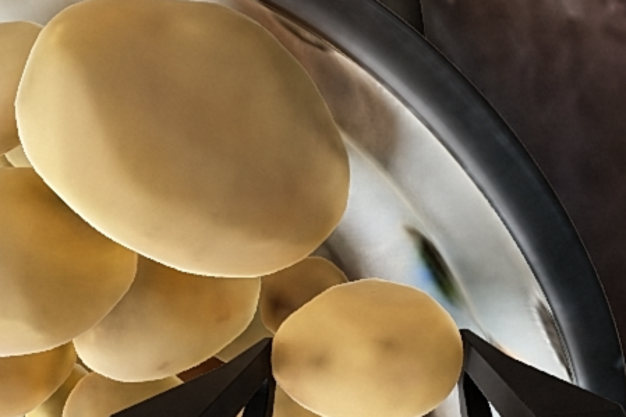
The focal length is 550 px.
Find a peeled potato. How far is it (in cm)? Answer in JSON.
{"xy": [409, 347], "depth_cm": 14.0}
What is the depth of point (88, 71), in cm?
10.9
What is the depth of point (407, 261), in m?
0.21
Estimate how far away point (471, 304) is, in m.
0.20
